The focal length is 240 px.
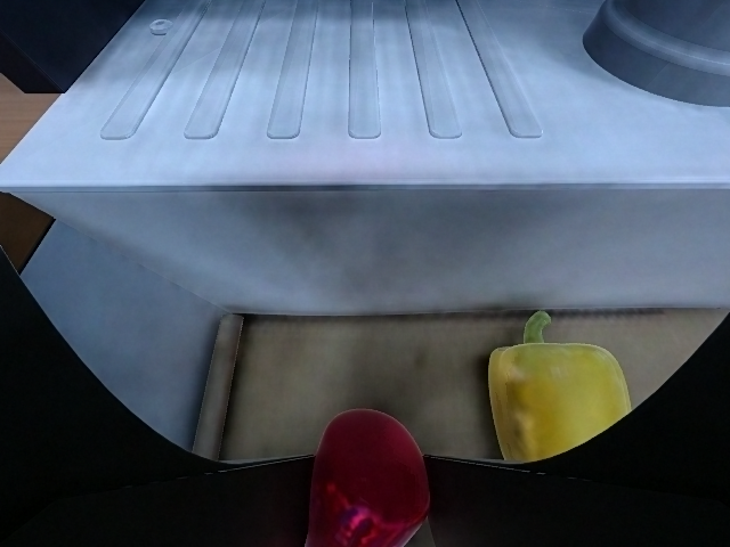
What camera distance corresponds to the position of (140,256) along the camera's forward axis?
0.076m

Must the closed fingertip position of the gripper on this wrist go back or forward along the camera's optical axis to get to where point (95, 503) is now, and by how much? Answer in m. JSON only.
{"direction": "back", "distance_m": 0.070}

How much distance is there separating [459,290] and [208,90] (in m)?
0.108

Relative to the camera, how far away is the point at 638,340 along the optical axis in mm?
130

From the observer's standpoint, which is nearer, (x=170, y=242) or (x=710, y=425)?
(x=710, y=425)

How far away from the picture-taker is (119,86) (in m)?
0.062

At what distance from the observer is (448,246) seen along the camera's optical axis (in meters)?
0.074

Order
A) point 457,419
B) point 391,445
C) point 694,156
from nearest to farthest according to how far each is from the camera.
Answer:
1. point 694,156
2. point 391,445
3. point 457,419

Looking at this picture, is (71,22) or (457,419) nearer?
(71,22)

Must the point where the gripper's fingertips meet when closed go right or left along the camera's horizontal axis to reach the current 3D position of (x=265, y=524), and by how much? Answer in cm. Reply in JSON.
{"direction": "left", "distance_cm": 1.9}

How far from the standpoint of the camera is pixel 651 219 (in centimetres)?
6.3

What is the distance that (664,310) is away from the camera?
5.42 inches

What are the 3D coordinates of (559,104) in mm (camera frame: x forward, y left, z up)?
(60, -49, 42)

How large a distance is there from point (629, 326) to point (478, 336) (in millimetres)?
83

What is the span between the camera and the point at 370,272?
9.0 cm

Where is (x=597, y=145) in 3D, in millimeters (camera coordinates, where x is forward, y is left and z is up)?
(54, -52, 29)

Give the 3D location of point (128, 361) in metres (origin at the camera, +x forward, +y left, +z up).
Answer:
(0.076, 0.075, -0.028)

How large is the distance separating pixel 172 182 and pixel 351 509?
9.2 cm

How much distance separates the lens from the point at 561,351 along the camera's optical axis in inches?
3.45

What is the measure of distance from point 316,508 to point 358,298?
0.074m

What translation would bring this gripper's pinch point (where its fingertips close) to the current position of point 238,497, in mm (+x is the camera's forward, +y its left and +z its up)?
(-51, 20, 37)

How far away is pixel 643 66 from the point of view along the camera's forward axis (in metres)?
0.061

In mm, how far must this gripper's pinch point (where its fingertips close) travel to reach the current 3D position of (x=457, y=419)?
54

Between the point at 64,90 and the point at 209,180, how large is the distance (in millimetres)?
53

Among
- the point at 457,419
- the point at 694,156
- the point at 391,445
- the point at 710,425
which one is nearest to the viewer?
the point at 710,425

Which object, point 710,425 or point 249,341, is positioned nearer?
point 710,425
